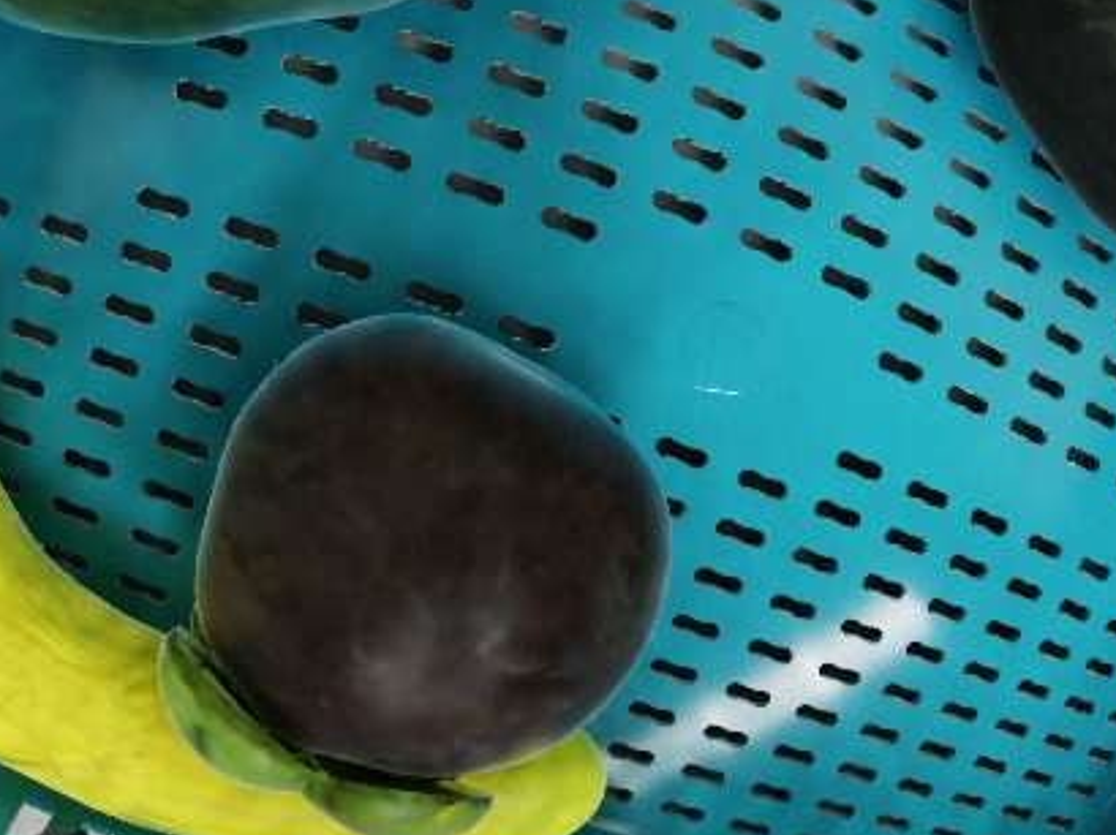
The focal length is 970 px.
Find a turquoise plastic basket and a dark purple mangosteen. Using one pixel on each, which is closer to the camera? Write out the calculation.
Turquoise plastic basket: at (700, 344), depth ≈ 14.8 cm
Dark purple mangosteen: at (464, 477), depth ≈ 10.0 cm
Depths: 10.0 < 14.8
Closer: dark purple mangosteen
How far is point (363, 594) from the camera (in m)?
0.100
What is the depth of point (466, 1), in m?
0.141
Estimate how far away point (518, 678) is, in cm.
10.7
